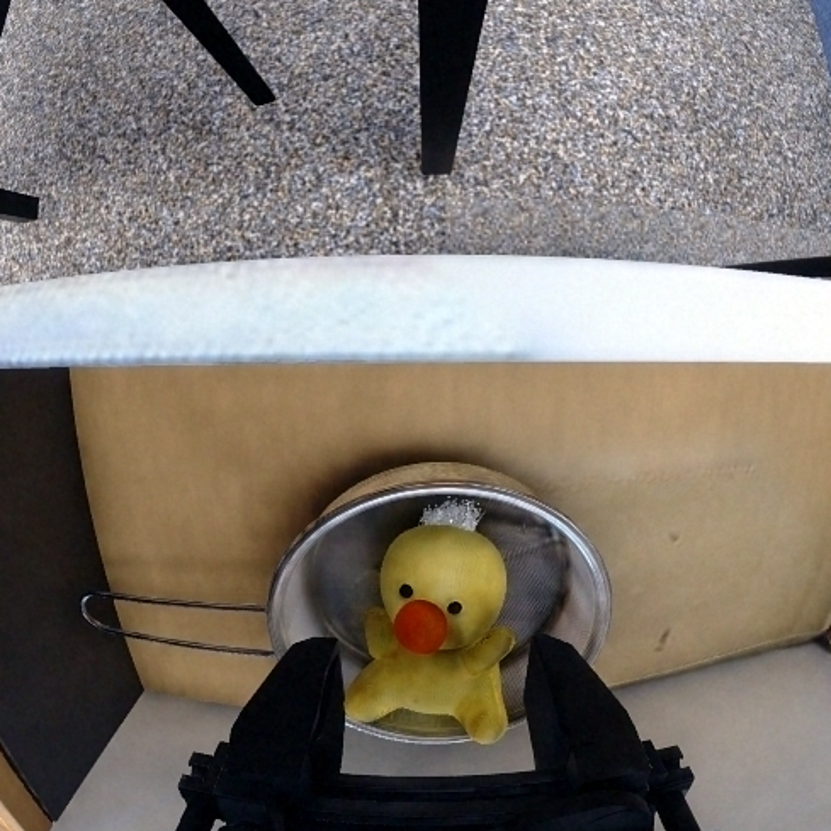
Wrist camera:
State the lateral offset of the yellow stuffed duck located at (437, 570) with respect to the gripper tips. Answer: 0.001 m to the right
displacement to pixel (376, 631), fingertip origin, gripper axes Answer: 0.016 m to the left, then 0.000 m up, then 0.018 m forward
Approach-axis distance from fingertips to the yellow stuffed duck located at (437, 570), please. Answer: 0.015 m
What's the lateral misalignment of pixel (347, 381) relative to the jaws? Answer: 0.024 m to the left
